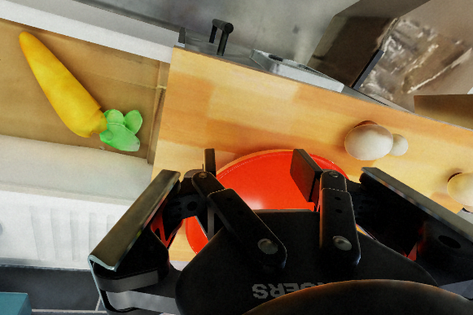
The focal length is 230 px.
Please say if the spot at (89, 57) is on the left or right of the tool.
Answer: I'm going with left.
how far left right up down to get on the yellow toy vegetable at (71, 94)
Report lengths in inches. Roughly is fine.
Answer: Translate 7 inches left and 1 inch up.
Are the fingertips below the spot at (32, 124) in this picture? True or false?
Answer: True.
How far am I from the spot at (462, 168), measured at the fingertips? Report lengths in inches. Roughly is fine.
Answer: 11 inches away.
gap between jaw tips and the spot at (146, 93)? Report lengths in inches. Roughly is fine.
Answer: 7 inches in a straight line.
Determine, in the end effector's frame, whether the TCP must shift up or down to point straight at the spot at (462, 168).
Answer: Go down.
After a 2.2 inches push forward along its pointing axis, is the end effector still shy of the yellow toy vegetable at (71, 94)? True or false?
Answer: true
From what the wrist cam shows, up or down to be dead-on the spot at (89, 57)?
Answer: Direction: up.
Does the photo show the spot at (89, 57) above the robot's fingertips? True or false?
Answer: True.
